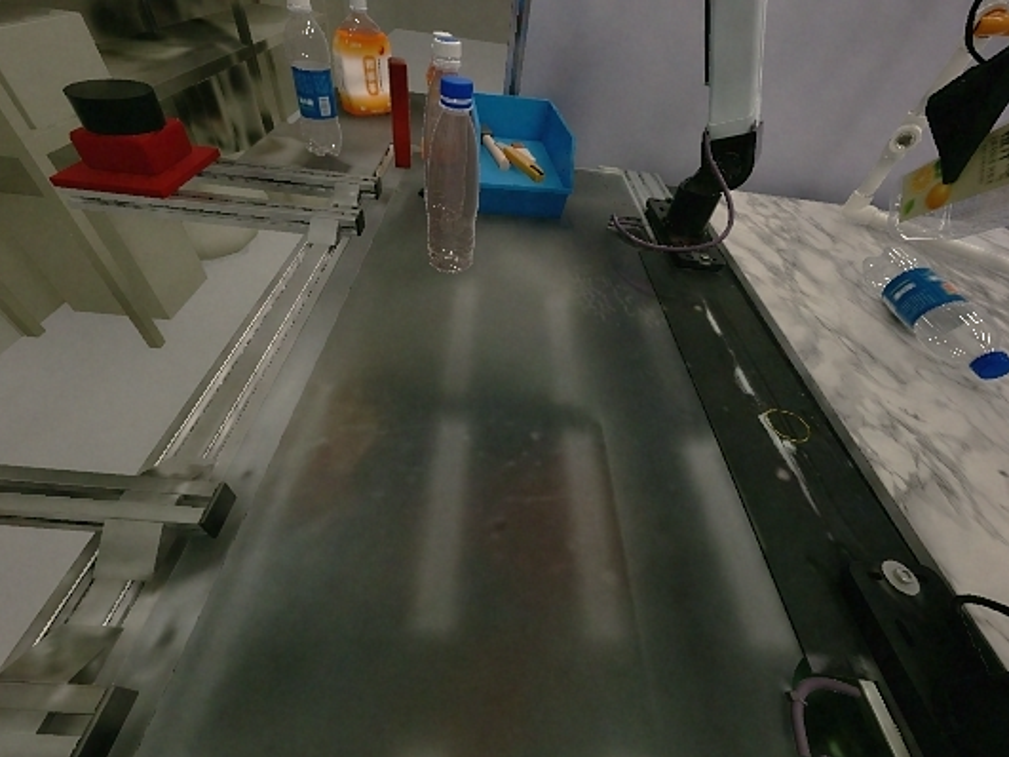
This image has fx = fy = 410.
range the bottle located at 318,124 to the red rectangular block located at 396,69	0.164 m
the orange bottle located at 360,69 → the clear bottle located at 956,320 length	1.052 m
physical length of the clear bottle located at 956,320	0.204 m
far object the clear bottle located at 956,320 vs the orange bottle located at 360,69	The orange bottle
